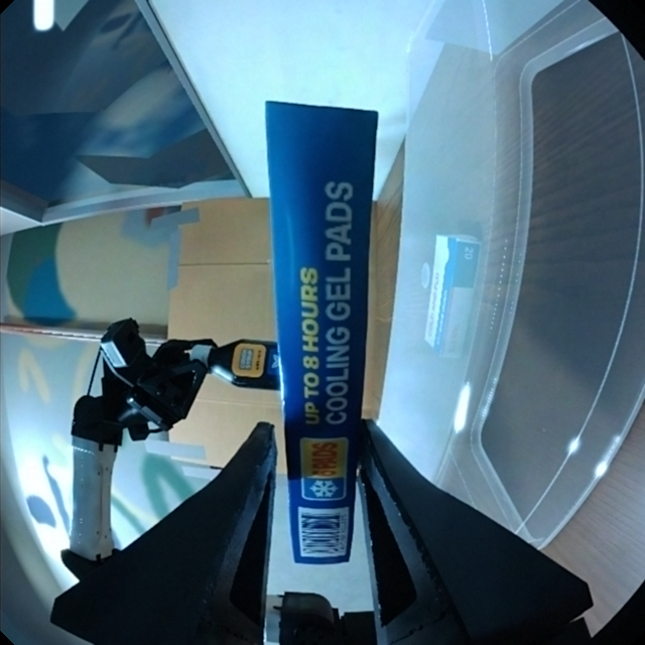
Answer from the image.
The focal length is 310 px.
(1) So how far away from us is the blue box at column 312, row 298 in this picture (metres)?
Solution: 0.06
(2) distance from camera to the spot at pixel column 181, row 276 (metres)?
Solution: 0.83
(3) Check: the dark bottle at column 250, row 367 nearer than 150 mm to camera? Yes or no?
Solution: no
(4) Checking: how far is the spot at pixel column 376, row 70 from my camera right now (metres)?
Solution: 0.34
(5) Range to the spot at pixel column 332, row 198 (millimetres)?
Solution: 58
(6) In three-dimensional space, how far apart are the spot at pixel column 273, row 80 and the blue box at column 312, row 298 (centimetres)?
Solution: 48
